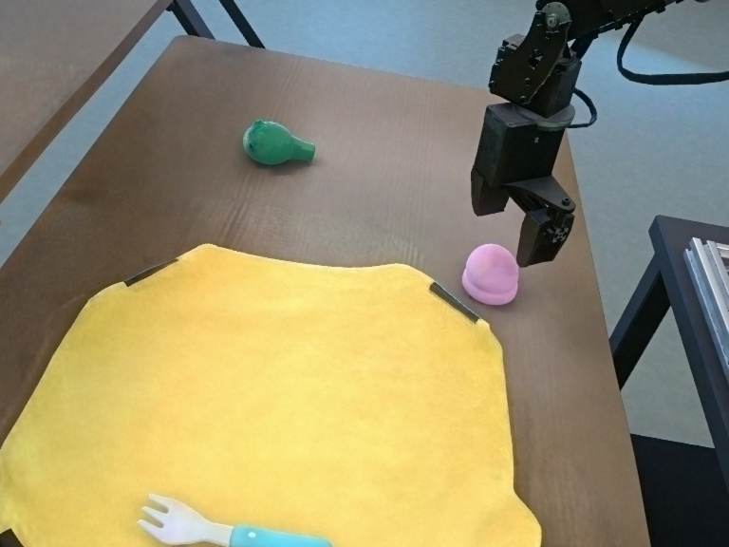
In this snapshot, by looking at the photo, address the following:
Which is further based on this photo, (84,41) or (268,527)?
(84,41)

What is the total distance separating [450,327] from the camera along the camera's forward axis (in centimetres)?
51.8

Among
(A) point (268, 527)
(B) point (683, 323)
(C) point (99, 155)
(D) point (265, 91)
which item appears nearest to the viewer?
(A) point (268, 527)

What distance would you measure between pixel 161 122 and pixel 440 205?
271 millimetres

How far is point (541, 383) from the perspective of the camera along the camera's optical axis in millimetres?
503

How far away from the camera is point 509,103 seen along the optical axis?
46.9cm

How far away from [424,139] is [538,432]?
1.148 feet

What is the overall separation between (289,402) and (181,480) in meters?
0.08

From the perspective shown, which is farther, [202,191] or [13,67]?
[202,191]

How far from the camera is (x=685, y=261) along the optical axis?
62.9 cm

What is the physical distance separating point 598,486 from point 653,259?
0.32m

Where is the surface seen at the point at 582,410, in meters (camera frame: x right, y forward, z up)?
(0.146, 0.490, -0.092)

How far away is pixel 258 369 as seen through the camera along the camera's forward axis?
1.554 ft

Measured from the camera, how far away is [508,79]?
0.45 metres

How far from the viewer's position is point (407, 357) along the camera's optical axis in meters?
0.50

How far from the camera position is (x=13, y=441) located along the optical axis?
0.41 meters

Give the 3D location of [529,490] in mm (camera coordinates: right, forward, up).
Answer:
(99, 437, -130)
